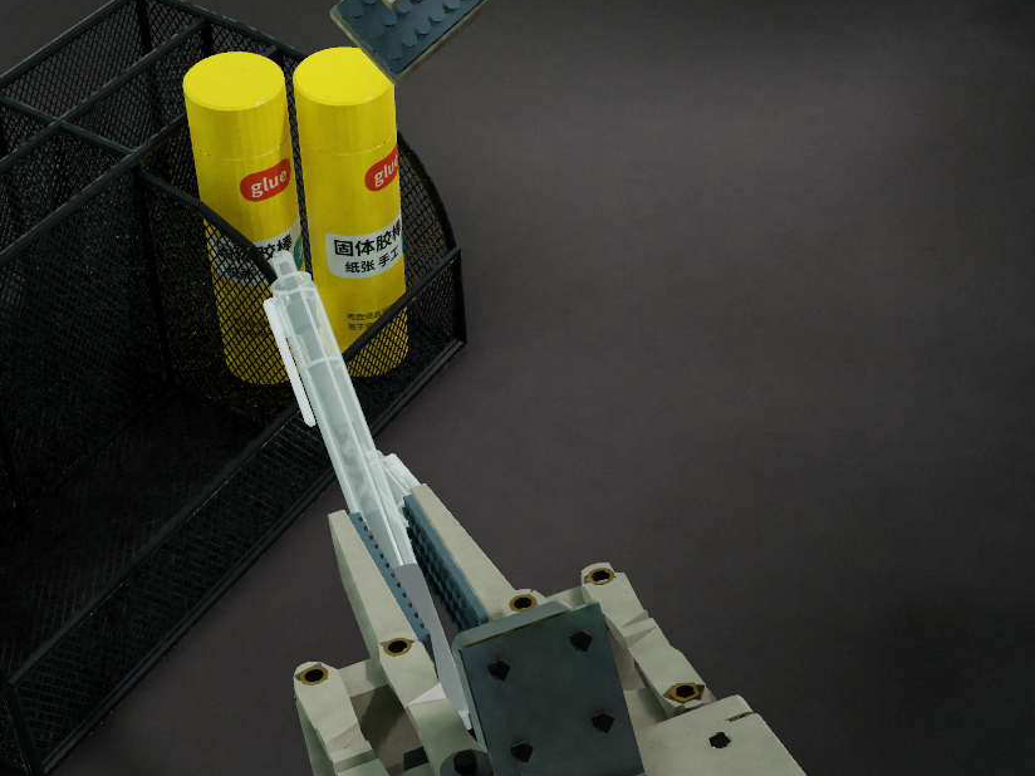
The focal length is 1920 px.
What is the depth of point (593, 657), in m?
0.351
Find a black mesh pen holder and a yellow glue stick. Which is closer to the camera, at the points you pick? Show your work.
Black mesh pen holder: pixel (33, 770), depth ≈ 53.7 cm
Yellow glue stick: pixel (342, 195), depth ≈ 60.5 cm
Comparison: 53.7 < 60.5
Closer to the camera: black mesh pen holder
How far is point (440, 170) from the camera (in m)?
0.754
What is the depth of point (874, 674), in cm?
58.9
